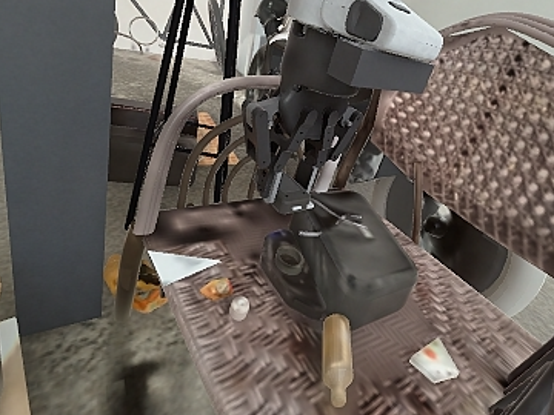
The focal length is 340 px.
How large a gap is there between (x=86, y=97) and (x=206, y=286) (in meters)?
0.35

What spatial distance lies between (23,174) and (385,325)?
0.61 metres

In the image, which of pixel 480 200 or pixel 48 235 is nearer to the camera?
pixel 480 200

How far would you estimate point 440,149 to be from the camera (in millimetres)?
663

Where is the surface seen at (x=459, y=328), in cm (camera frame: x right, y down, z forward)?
(28.4, 17.8, 54.5)

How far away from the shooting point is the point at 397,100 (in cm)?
71.7

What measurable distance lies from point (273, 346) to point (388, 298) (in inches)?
6.39

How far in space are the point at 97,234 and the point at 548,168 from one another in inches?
32.51

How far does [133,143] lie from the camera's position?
117.7cm

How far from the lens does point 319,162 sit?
1.141 ft

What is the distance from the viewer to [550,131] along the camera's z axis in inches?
20.70

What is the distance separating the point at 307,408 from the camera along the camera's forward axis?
0.41 meters

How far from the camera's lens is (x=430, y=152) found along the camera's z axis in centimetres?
67.6

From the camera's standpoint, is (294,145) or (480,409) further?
(480,409)

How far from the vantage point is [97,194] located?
0.67 meters

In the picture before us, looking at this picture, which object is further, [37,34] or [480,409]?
[37,34]

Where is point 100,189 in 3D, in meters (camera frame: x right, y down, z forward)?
(-0.315, -0.044, 0.668)
